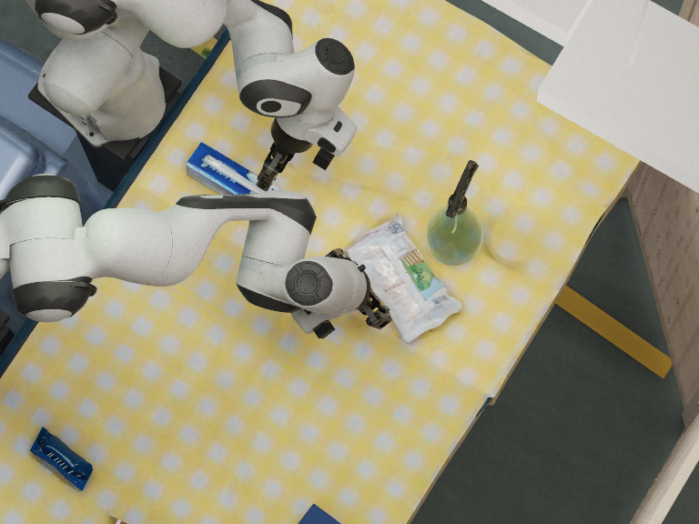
Along the viewing direction, how far away is the toothbrush at <224, 167> in feet? Answer in JSON. Answer: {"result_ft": 14.2}
What's the range from the camera to the green spray bottle at <454, 243> in feet? Answer in JSON. Answer: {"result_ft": 13.8}
Work out how far the surface at <131, 448> is from the toothbrush at <224, 167>. Report lengths in feet. Answer in JSON. Answer: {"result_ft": 1.6}
Tell me how far it is between the surface at <181, 367> and the green spray bottle at <454, 243>. Report lengths in feet. Answer in JSON. Answer: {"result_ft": 1.7}
How far do you reckon the surface at <218, 433> is from the surface at <288, 302> in feet? Answer in JSON. Answer: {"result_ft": 1.4}
how far away is the surface at <218, 433> from the camera in this shot
Report lengths in feet. Answer in JSON. Answer: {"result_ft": 14.0}
In this image, is the surface at <181, 367> over 30 ft away from the camera? Answer in JSON. Answer: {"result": false}
The surface at <111, 327> closer than 20 ft to the lens? Answer in JSON. Answer: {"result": true}
